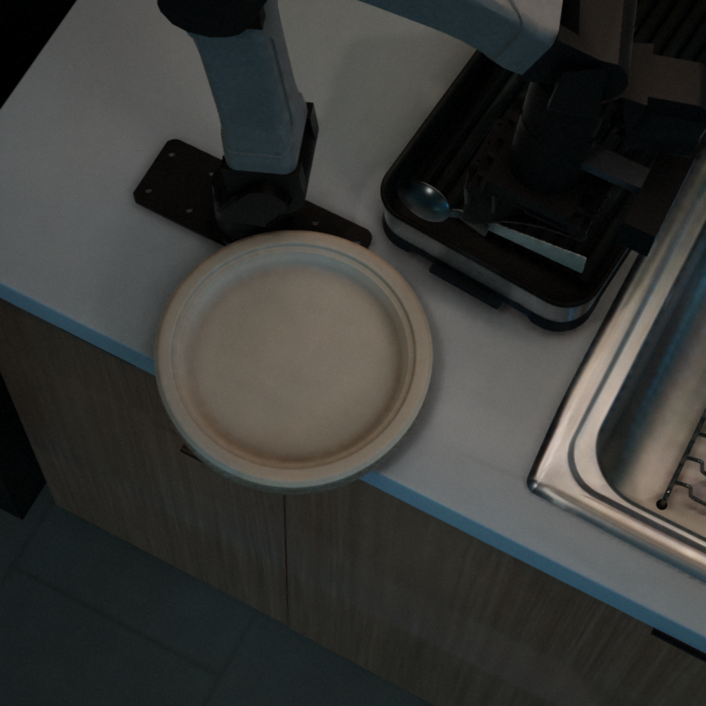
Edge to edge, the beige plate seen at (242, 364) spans 0.7 ft.
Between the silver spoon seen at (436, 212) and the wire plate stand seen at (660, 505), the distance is 1.1 ft.
